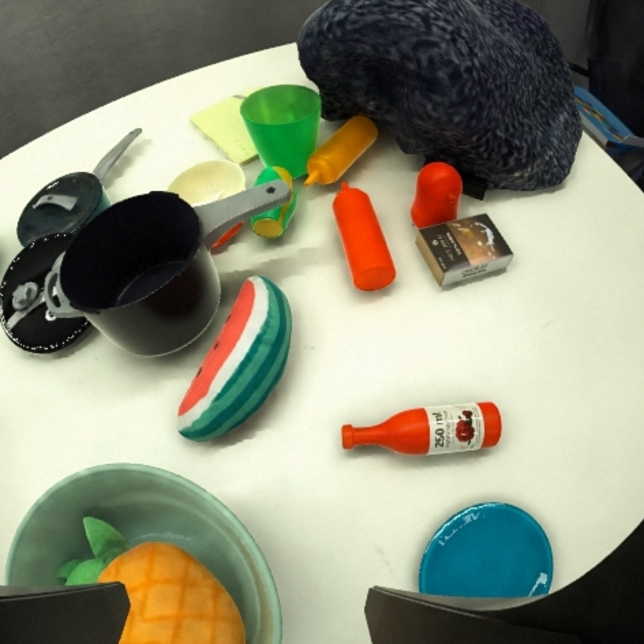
Aiming the tool tip at point (414, 360) without moving forward requires 4.7 inches right and 0.5 inches up.
Point (516, 296) sits 12.2 inches from the camera.
To reach the orange pineapple plushie at pixel (161, 636), the hand has to go left.
